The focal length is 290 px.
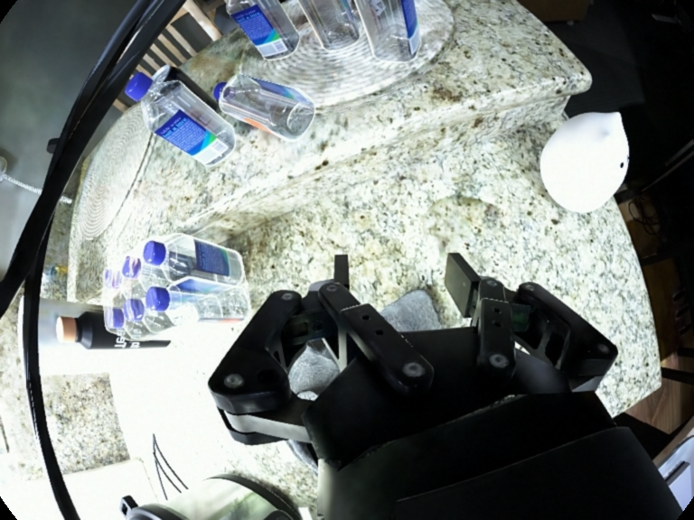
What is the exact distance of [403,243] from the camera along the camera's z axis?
0.40m

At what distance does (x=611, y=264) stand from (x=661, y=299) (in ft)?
4.22

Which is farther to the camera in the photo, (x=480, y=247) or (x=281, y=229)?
(x=281, y=229)

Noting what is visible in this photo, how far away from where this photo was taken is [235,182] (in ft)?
1.19

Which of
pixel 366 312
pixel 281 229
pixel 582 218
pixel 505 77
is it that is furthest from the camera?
pixel 281 229

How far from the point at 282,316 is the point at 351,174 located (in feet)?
1.11

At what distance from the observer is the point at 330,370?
371 mm

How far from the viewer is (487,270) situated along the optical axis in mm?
358

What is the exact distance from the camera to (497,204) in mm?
367

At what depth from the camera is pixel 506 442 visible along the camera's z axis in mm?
31

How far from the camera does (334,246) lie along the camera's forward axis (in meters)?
0.43

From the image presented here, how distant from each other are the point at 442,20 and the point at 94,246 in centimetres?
80.6

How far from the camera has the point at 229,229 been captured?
462 mm

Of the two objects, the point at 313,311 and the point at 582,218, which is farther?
the point at 582,218

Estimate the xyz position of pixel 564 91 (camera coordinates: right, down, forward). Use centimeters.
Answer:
(28.9, -22.4, 26.2)

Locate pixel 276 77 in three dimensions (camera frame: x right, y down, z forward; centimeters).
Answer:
(-11.0, -28.4, 37.8)

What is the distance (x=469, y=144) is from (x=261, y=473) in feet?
2.12
